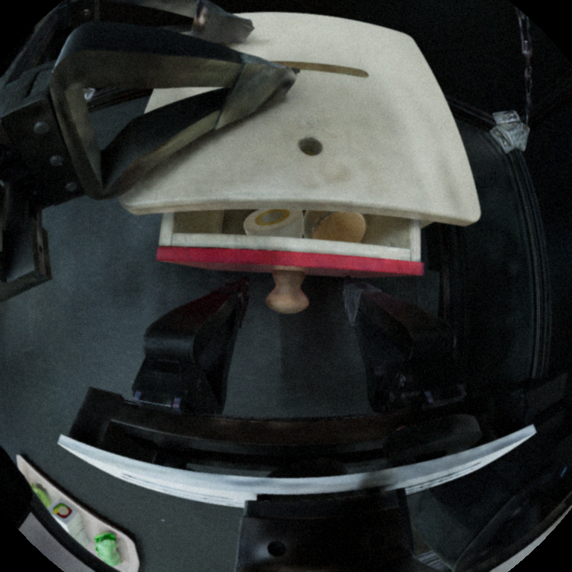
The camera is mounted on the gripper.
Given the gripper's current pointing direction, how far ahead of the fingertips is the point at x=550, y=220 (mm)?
86 mm
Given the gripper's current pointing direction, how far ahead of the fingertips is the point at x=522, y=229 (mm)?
85 mm
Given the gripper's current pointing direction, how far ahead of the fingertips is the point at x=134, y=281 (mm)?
27 mm
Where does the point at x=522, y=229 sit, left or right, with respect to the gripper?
right
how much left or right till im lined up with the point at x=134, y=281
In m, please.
left: 0.132 m
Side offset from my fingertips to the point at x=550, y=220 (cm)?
right: 35.6 cm
